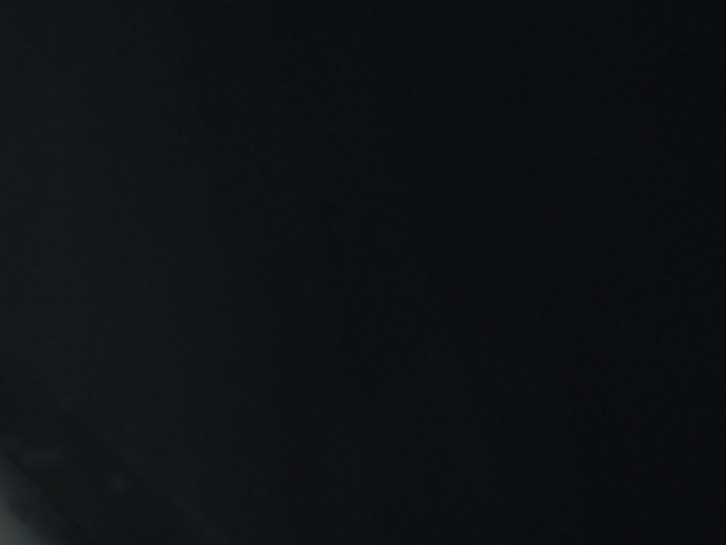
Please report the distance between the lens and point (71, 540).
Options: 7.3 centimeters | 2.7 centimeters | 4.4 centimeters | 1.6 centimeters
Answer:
7.3 centimeters
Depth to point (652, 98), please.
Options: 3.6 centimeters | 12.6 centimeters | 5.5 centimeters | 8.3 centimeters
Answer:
8.3 centimeters
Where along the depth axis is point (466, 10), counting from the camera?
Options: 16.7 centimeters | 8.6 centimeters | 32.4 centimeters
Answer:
8.6 centimeters
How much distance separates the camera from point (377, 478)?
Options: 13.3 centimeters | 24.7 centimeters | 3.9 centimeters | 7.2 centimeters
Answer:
7.2 centimeters
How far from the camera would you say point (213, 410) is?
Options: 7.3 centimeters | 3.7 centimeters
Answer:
7.3 centimeters
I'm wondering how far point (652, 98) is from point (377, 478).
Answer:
2.8 centimeters
